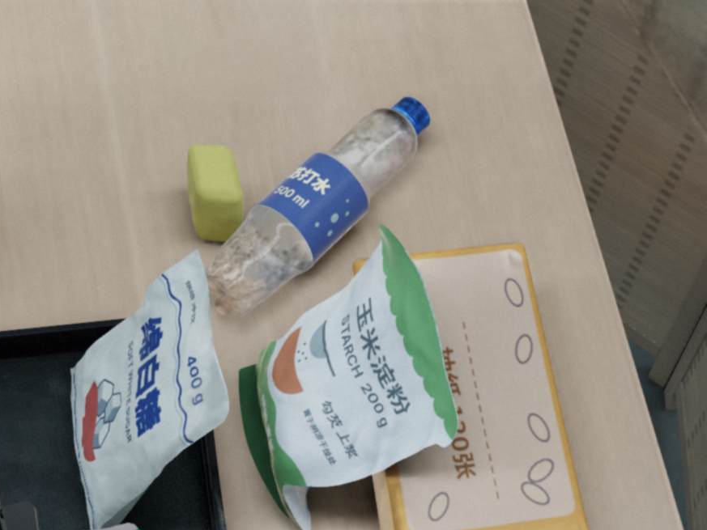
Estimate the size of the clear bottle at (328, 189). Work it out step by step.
Actual span ≈ 20.6 cm
Opposite edges: (215, 303), (404, 115)
Span in the image = √((404 - 215)² + (303 - 115)²) = 267 px
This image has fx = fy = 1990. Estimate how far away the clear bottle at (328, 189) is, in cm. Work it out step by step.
Distance = focal length × actual span / span in the image = 1990 × 20.6 / 267 = 153.5 cm
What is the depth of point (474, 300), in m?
1.41
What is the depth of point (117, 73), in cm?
158.5
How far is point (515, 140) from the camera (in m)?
1.57
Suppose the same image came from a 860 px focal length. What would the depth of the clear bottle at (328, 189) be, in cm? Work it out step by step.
Distance = focal length × actual span / span in the image = 860 × 20.6 / 267 = 66.4 cm
